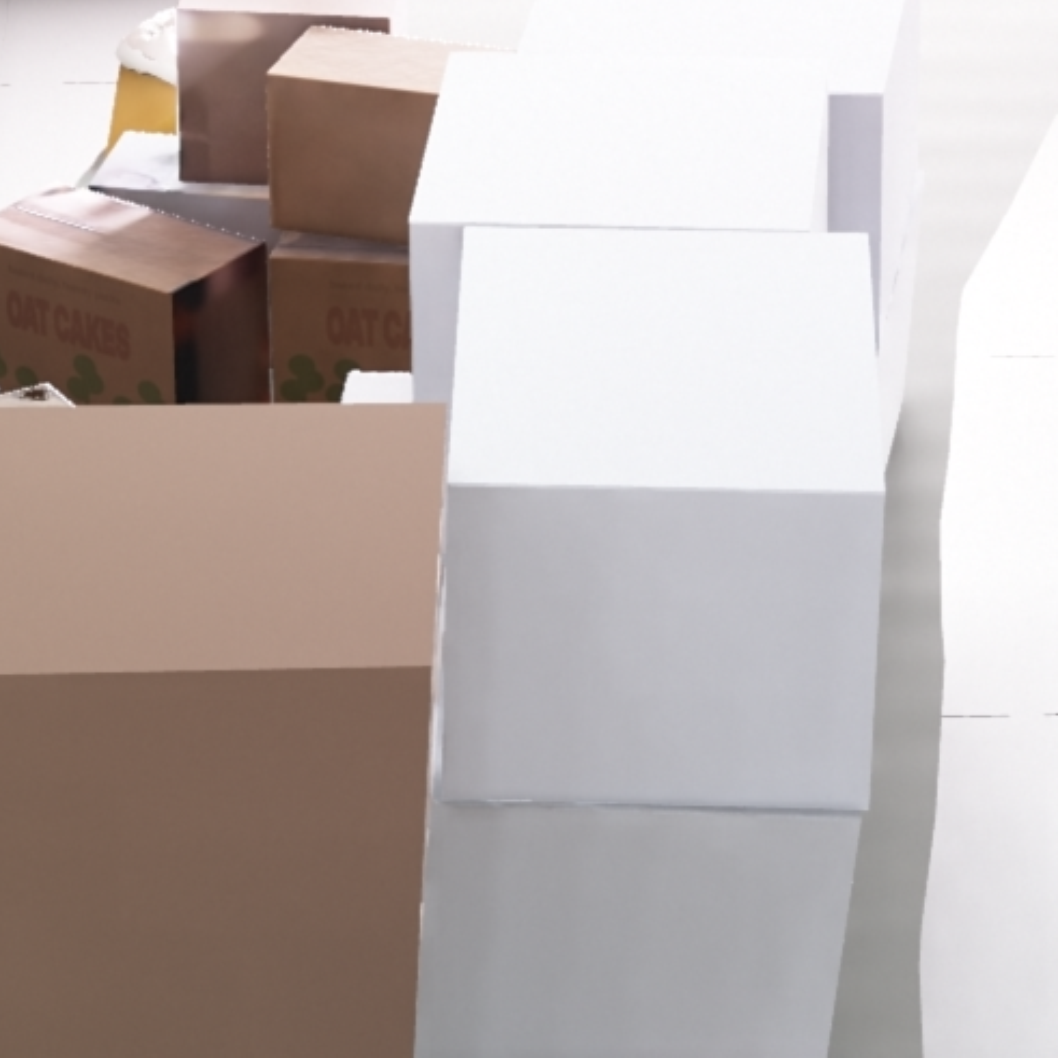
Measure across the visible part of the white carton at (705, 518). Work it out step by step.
Physical span ≈ 30.1 cm
Endpoints: (446, 513), (883, 522)
Apparent span = √((883 - 446)² + (522 - 513)²) = 437 px
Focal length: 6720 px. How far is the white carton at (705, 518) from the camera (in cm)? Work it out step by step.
Distance = focal length · physical span / apparent span = 6720 · 30.1 / 437 = 462.9 cm
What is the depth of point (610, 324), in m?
4.873
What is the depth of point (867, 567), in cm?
464.0
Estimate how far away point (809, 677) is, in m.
4.682
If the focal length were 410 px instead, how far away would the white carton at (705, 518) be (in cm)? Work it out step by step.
Distance = focal length · physical span / apparent span = 410 · 30.1 / 437 = 28.2 cm
